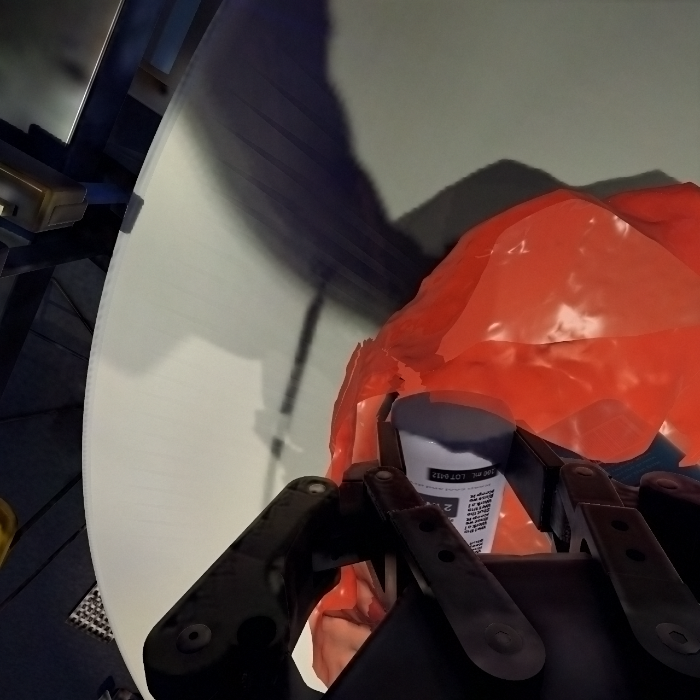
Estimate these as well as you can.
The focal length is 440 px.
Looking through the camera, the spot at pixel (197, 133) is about 16.8 cm away.
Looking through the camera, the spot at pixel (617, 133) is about 16.6 cm away.
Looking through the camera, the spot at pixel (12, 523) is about 63.2 cm away.
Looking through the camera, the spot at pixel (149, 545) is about 24.2 cm away.
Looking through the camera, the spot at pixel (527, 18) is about 15.3 cm away.
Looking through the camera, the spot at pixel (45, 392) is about 139.0 cm away.
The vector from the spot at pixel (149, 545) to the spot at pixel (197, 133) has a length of 21.0 cm.
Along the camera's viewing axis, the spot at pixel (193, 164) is 17.2 cm out.
